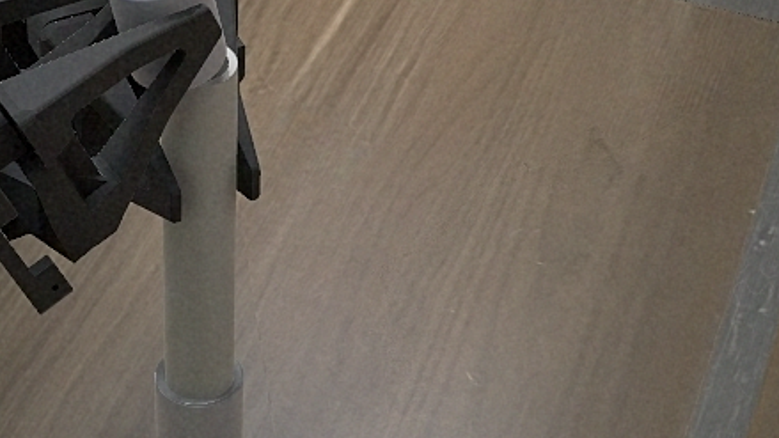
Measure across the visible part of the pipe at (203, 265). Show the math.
Real size ≈ 2.6 cm
Edges: (163, 265), (236, 265)
Apparent size = 236 - 163 = 73 px
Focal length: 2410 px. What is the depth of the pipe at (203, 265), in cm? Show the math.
Distance from the camera = focal length · real size / apparent size = 2410 · 2.6 / 73 = 85.8 cm
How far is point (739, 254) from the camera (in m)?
1.10
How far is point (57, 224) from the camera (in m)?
0.76
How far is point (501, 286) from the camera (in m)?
1.08
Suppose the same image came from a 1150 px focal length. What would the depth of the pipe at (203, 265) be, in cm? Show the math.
Distance from the camera = focal length · real size / apparent size = 1150 · 2.6 / 73 = 41.0 cm
